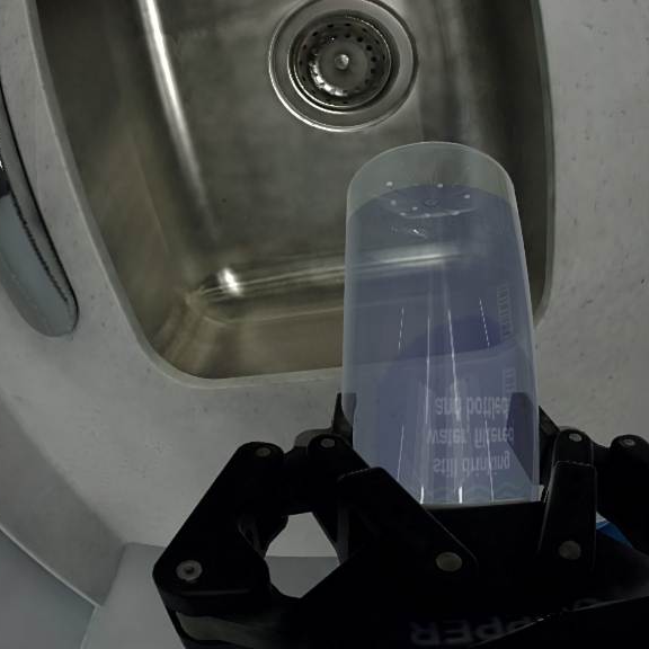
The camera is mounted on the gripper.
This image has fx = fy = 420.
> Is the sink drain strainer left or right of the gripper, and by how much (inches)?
left 2.0 inches
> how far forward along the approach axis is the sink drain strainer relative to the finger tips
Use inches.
approx. 7.4 inches
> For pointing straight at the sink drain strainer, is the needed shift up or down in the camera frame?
up
